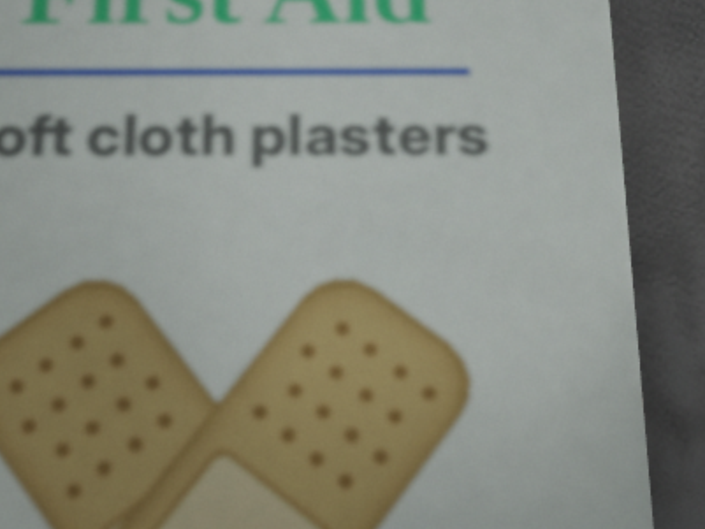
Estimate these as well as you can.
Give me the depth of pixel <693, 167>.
11.1 cm

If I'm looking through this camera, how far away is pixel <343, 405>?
8.0 cm

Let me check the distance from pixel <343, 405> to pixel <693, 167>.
5.2 cm

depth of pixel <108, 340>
8.1 cm

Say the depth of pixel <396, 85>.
8.7 cm

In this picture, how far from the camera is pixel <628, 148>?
11.2 cm

